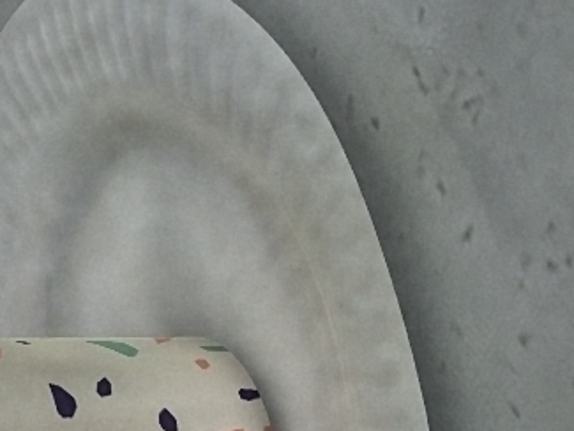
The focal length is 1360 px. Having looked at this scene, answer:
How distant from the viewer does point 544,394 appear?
24.7 cm

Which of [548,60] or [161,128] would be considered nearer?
[548,60]

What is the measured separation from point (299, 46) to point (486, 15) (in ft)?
0.192

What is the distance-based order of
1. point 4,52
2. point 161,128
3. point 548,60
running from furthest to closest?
point 4,52 → point 161,128 → point 548,60

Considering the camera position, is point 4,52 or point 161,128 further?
point 4,52

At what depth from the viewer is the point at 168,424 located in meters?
0.295

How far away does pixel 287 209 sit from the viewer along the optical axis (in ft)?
0.970

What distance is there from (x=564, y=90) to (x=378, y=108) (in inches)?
2.00

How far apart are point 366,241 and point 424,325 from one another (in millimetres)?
23

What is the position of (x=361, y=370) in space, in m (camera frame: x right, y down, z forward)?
(0.015, 0.031, 0.276)

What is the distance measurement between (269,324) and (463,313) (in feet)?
0.206

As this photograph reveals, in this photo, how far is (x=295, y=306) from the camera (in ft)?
0.999

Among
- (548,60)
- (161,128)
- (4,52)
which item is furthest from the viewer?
(4,52)

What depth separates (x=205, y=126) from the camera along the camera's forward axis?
317 millimetres

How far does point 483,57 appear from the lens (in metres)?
0.255

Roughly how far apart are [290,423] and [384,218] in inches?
2.25

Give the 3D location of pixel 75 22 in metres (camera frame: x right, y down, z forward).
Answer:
(-0.053, -0.048, 0.346)

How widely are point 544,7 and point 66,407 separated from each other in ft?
0.415

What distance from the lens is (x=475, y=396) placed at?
0.858 ft

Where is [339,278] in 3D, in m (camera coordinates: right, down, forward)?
(0.011, 0.013, 0.277)

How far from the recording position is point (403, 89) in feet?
0.898

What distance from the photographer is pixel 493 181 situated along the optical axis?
255mm
